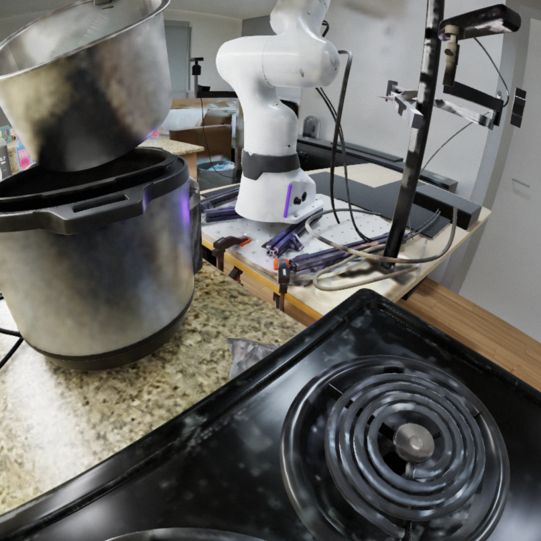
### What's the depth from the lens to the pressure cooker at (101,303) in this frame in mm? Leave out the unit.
239

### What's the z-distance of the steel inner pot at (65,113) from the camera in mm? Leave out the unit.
201

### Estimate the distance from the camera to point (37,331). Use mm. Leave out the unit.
237

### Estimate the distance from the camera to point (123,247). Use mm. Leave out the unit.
233

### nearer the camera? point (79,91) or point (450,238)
point (79,91)

